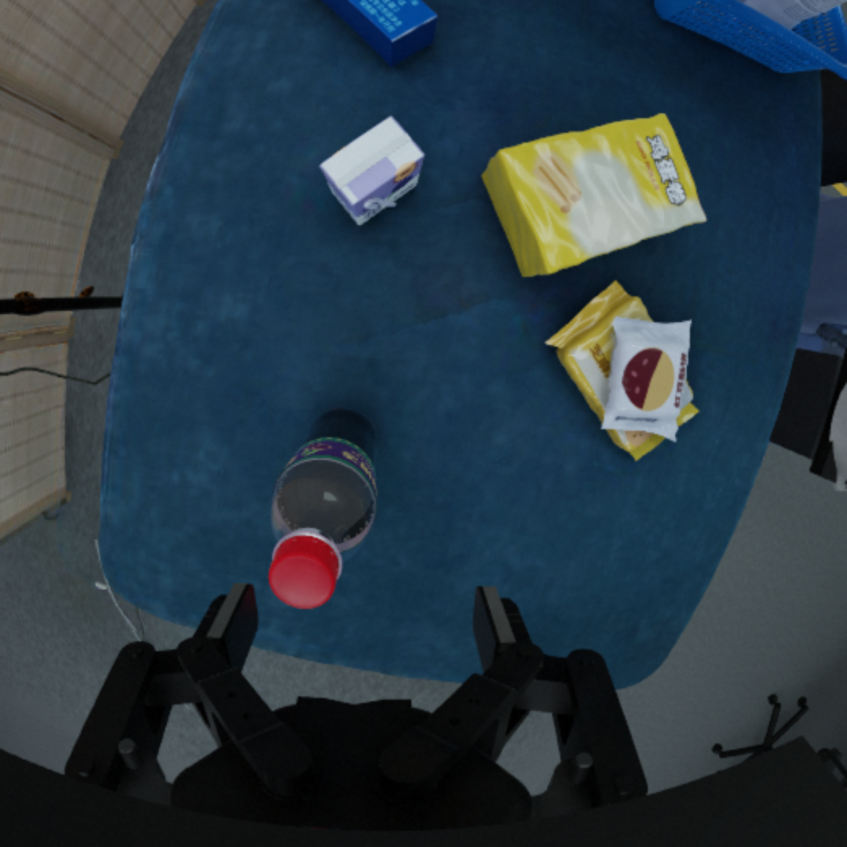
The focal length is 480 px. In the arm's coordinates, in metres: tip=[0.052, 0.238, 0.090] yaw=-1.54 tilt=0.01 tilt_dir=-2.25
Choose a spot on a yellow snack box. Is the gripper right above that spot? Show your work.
Yellow snack box: at (645, 174)
Spot straight below the gripper: (370, 514)
Error right in the image ~ 0.215 m
Error up in the image ~ 0.227 m
Image right, in the arm's axes = (cos(yaw), sin(yaw)) = (cos(-1.54), sin(-1.54)) = (0.031, -1.000)
Image up, in the arm's axes = (-sin(yaw), cos(yaw)) = (1.000, 0.031)
Move = error right * image right + error up * image up = 0.215 * (0.031, -1.000) + 0.227 * (1.000, 0.031) = (0.234, -0.208) m
Target = tip + move = (0.052, 0.238) + (0.234, -0.208) = (0.286, 0.030) m
Length of the move = sqrt(0.234**2 + (-0.208)**2) = 0.313 m
Lined up (within 0.02 m)? 0.313 >= 0.02, so no
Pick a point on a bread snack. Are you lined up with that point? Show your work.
Bread snack: at (655, 353)
Spot straight below the gripper: (370, 514)
Error right in the image ~ 0.232 m
Error up in the image ~ 0.081 m
Image right, in the arm's axes = (cos(yaw), sin(yaw)) = (cos(-1.54), sin(-1.54)) = (0.031, -1.000)
Image up, in the arm's axes = (-sin(yaw), cos(yaw)) = (1.000, 0.031)
Move = error right * image right + error up * image up = 0.232 * (0.031, -1.000) + 0.081 * (1.000, 0.031) = (0.088, -0.229) m
Target = tip + move = (0.052, 0.238) + (0.088, -0.229) = (0.140, 0.009) m
Length of the move = sqrt(0.088**2 + (-0.229)**2) = 0.245 m
Lined up (within 0.02 m)? 0.245 >= 0.02, so no
